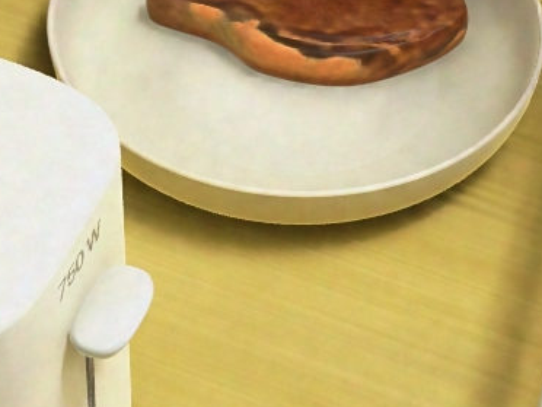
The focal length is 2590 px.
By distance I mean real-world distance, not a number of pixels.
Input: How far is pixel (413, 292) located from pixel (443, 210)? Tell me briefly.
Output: About 4.8 cm apart.
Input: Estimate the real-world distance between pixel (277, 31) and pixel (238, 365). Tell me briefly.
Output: Just about 17.1 cm.
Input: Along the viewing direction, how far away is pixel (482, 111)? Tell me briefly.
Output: Pixel (482, 111) sits about 110.7 cm away.
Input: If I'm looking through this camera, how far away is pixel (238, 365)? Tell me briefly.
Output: 101.2 cm, roughly.
